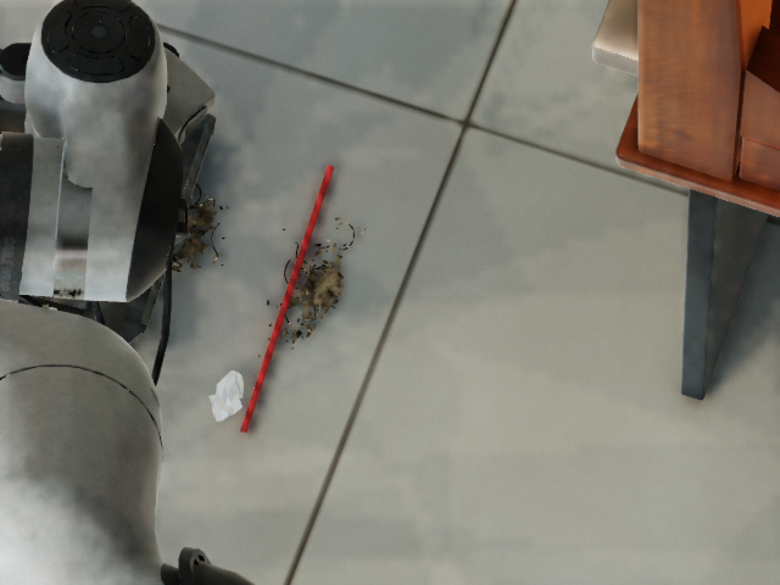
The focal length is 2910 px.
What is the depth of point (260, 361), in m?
2.130
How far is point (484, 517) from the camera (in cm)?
207.9
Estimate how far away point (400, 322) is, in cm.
213.2
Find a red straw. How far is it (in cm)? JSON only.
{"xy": [252, 402], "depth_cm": 211.4}
